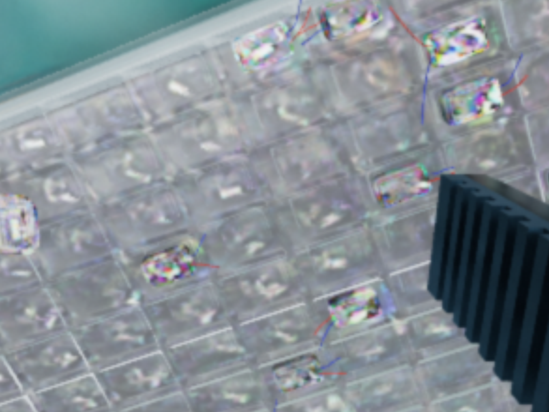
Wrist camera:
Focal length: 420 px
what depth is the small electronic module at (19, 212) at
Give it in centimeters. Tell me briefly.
About 17.1 cm from the camera.
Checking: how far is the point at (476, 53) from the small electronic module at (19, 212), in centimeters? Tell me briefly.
About 19.8 cm, straight-line.
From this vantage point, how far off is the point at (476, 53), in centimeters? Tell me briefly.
16.9 cm or so.
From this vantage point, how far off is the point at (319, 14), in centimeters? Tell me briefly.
Looks like 15.7 cm.
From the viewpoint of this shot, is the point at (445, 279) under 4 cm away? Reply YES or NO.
NO
